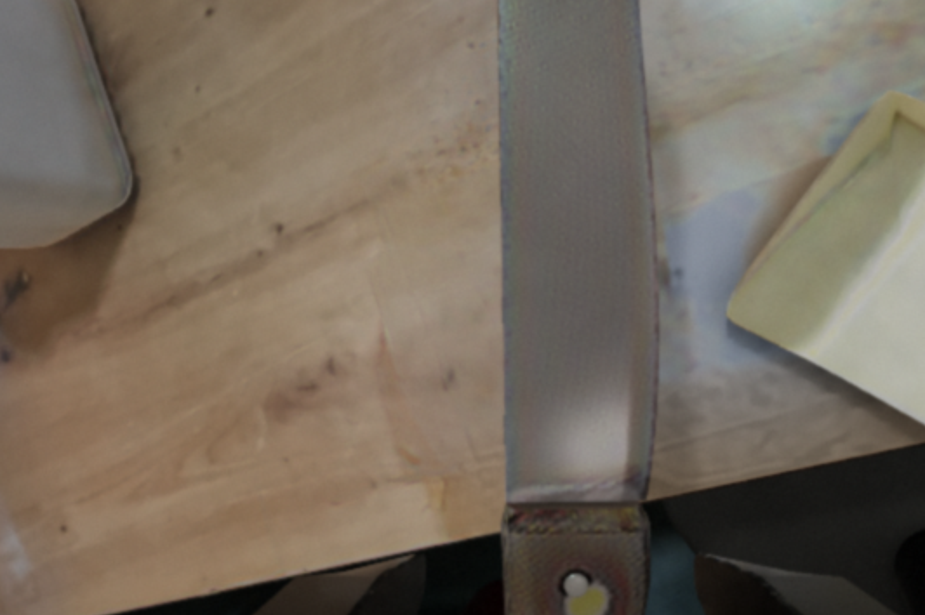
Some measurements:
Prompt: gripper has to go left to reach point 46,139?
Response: Yes.

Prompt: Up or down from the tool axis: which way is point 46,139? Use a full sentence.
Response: For pointing at point 46,139, the required vertical shift in gripper coordinates is up.

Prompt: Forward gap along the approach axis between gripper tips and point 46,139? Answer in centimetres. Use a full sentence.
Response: The fingertips would come level with point 46,139 after a forward move of 21.4 cm.

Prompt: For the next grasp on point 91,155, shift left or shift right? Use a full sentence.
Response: From the hand's current position, point 91,155 is to the left.

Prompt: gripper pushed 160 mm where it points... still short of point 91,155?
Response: Yes.

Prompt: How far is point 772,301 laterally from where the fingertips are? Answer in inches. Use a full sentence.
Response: The off-center distance of point 772,301 from the gripper centerline is 3.7 in to the right.

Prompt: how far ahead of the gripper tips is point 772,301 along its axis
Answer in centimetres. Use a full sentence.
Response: Counting only the direction the gripper points, point 772,301 is ahead of the jaw tips by 12.3 cm.

